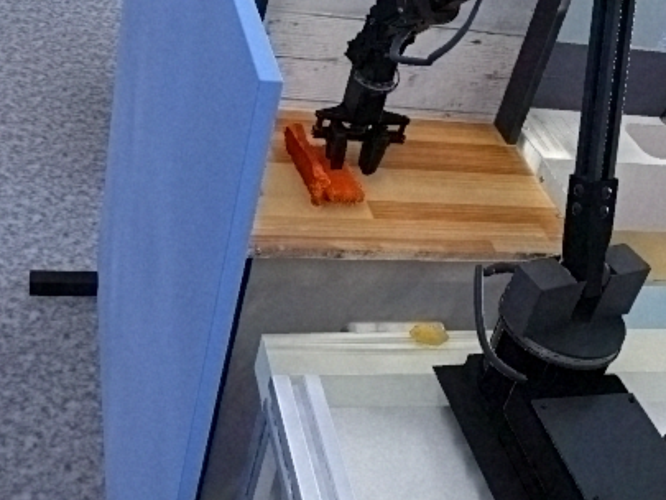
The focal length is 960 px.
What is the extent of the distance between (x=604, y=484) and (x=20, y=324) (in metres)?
1.043

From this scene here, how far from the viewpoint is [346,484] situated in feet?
2.281

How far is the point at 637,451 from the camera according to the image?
693mm

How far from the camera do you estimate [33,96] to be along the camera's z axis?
1.970m

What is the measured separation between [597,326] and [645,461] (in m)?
0.106

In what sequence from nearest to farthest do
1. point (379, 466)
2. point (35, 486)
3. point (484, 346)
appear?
point (484, 346) → point (379, 466) → point (35, 486)

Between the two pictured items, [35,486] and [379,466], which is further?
[35,486]

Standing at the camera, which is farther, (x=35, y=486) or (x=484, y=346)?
(x=35, y=486)

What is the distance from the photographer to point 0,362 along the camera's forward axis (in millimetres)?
1402

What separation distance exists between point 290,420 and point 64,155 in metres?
1.243

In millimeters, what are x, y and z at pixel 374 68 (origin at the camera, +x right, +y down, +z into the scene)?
(39, -174, 915)

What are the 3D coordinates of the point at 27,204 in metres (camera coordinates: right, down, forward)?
(-0.543, -0.080, 1.693)

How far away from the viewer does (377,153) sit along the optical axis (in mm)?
985

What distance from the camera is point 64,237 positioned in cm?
164.7

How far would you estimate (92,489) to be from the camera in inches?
50.09

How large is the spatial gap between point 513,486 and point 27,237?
1130 mm

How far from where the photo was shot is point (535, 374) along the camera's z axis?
734 millimetres
